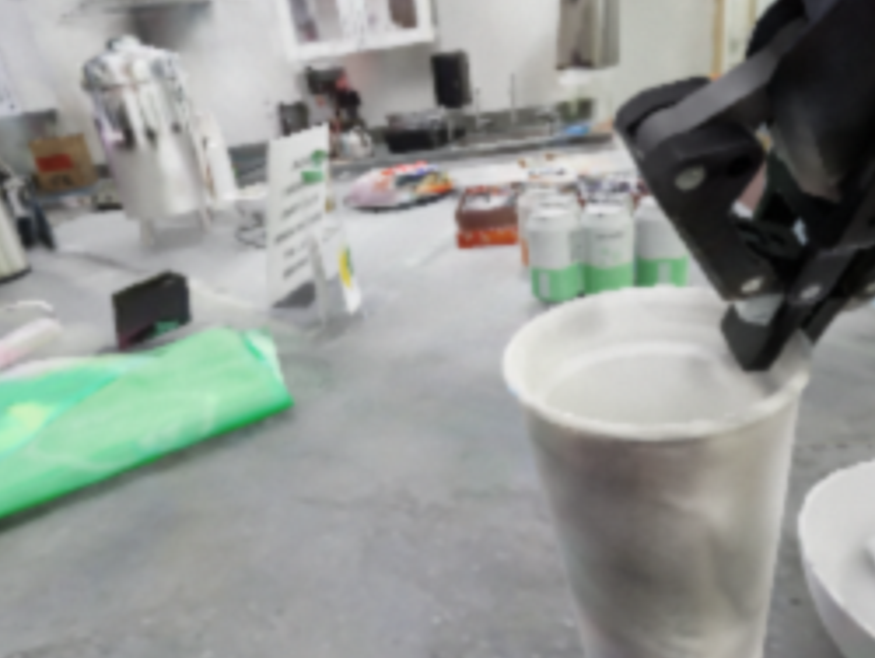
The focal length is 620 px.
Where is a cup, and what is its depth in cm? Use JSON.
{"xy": [687, 638], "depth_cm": 19.9}
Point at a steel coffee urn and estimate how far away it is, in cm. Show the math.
Position in the image: (127, 99)
Opposite edges: (120, 38), (178, 212)
Size in pixels = √((178 − 120)² + (212 − 38)²) = 183 px
Actual size ≈ 39.3 cm
Depth = focal length × actual size / size in pixels = 620 × 39.3 / 183 = 133.1 cm
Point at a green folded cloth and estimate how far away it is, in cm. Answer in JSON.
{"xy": [117, 397], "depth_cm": 67.9}
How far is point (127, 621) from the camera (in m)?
0.436
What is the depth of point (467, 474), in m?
0.532
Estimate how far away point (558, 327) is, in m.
0.234
